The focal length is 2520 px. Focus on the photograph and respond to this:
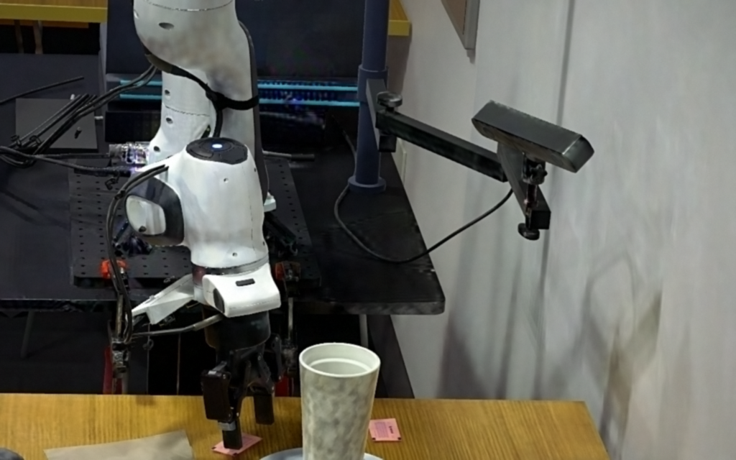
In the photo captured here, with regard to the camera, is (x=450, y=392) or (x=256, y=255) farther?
(x=450, y=392)

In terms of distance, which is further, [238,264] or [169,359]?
[169,359]

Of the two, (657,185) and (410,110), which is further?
(410,110)

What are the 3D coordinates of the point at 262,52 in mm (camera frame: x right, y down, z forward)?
(-150, -252, 3580)

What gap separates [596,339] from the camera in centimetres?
314.0

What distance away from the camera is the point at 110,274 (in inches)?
120.17

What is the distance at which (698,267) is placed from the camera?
2662 millimetres

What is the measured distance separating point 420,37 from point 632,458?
1.92 meters

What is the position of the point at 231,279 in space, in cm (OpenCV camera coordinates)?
(-15.1, 5.5, 279.1)

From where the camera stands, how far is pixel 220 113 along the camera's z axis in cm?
286.8

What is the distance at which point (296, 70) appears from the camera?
3602mm

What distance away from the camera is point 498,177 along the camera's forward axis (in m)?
3.04

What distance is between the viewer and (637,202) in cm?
294.7

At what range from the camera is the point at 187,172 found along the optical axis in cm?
278.1

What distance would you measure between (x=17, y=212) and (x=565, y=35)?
0.77 metres

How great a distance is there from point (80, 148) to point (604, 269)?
818 millimetres

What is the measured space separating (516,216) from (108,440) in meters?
0.99
